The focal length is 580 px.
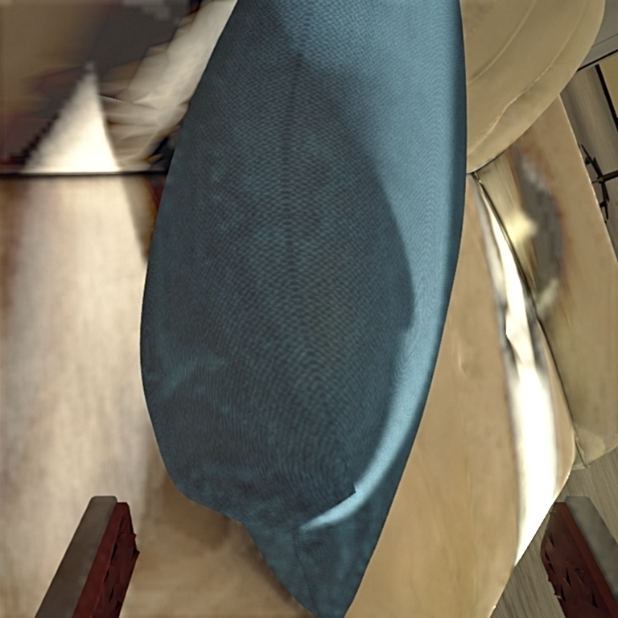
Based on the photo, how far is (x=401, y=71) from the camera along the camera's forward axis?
0.25 m

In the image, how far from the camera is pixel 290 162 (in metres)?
0.18

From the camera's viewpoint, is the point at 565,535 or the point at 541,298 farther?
the point at 541,298

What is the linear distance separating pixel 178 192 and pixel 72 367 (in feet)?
0.70

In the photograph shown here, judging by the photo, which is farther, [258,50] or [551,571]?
[258,50]

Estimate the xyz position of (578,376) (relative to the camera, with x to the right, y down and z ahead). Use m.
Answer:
(0.518, 0.131, 1.106)

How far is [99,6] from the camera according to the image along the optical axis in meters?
0.31

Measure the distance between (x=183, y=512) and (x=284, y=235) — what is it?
0.981 feet

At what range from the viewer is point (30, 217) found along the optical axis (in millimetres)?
385

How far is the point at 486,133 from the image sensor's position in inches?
35.69

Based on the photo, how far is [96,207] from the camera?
0.43 meters

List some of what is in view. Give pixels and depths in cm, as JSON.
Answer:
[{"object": "blue cushion", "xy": [291, 269], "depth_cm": 14.2}]

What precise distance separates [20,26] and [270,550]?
0.34 metres

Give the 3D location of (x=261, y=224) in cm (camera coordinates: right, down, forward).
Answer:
(-1.3, -2.3, 15.9)

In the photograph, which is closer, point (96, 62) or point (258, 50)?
point (258, 50)

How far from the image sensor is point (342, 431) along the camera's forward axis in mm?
106

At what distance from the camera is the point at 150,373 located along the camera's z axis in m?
0.17

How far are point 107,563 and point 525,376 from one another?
96.0 centimetres
